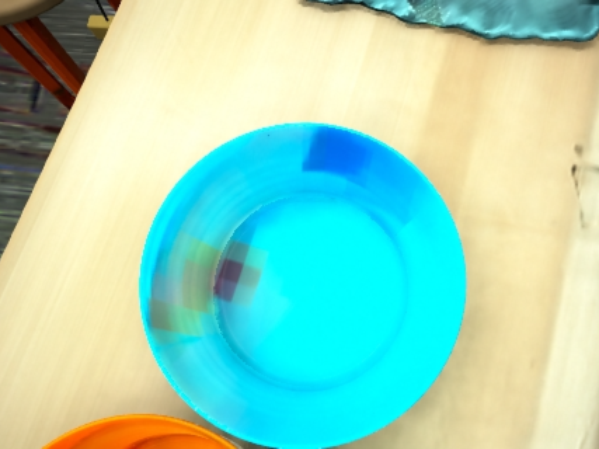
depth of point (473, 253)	21.4 cm.
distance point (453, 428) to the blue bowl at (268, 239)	11.6 cm.
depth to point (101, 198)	23.7 cm.
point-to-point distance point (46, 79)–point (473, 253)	111.8 cm.
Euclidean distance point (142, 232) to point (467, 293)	15.9 cm.
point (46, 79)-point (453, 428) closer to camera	Point (453, 428).
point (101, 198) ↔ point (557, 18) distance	25.0 cm.
